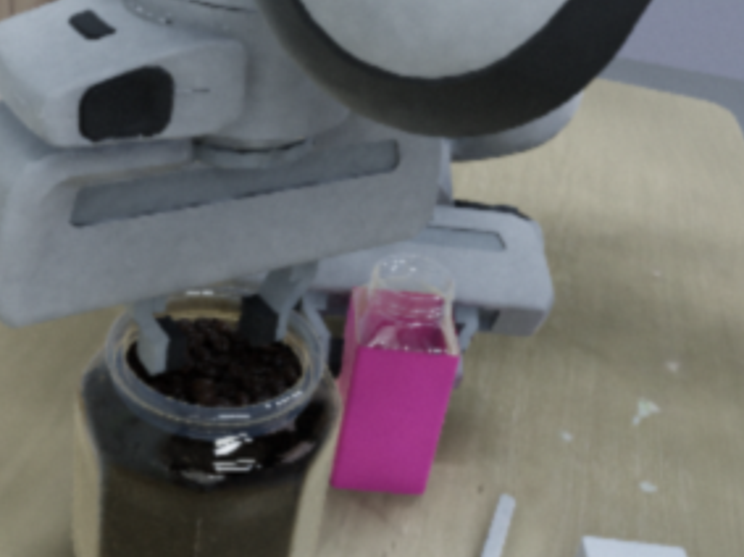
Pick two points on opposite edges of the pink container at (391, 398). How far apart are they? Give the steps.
Physical span: about 13.7 cm
Edge pixels: (374, 490), (418, 254)
Apparent span = sqrt((418 - 374)^2 + (490 - 254)^2) = 240 px
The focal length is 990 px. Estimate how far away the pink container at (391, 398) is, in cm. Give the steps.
Distance from the camera = focal length * physical span / apparent span = 990 * 13.7 / 240 = 56.5 cm
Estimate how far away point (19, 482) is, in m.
0.531
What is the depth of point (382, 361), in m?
0.515
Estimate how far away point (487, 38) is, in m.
0.206
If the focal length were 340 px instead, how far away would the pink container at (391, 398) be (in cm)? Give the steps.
Distance from the camera = focal length * physical span / apparent span = 340 * 13.7 / 240 = 19.4 cm
